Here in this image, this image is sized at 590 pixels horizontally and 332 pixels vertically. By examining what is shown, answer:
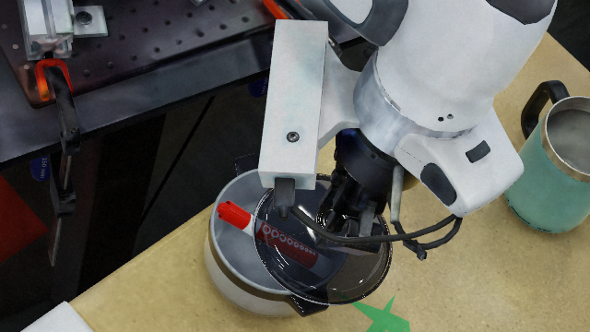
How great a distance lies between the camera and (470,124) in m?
0.90

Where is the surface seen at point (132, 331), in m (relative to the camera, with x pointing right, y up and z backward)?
(-0.140, -0.143, -1.152)

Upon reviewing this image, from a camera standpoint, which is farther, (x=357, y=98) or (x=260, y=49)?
(x=260, y=49)

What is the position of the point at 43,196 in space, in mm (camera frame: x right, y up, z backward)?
(-380, -47, -2018)

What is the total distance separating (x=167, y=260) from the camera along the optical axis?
1.19 metres

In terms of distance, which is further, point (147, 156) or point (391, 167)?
point (147, 156)

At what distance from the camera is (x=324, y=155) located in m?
1.29

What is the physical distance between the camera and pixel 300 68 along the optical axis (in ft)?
3.10

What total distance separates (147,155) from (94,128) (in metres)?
0.27

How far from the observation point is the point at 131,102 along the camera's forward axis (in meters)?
1.26

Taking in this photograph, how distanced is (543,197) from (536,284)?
0.276ft

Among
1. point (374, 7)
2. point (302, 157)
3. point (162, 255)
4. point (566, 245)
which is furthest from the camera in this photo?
point (566, 245)

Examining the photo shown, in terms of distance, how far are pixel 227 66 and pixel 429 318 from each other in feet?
1.03

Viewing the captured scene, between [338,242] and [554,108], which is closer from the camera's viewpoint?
[338,242]

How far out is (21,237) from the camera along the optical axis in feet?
6.48

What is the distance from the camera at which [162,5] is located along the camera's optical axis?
1.31 meters

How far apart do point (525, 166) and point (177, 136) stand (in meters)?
0.96

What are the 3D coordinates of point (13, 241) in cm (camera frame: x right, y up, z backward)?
(-41.5, -11.1, -196.9)

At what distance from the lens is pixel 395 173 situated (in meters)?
0.94

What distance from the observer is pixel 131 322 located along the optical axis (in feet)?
3.79

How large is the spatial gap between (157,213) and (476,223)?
0.85 metres

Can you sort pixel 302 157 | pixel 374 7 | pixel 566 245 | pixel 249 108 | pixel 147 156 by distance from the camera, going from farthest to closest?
pixel 249 108 > pixel 147 156 > pixel 566 245 > pixel 302 157 > pixel 374 7

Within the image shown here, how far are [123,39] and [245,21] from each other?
12.5cm
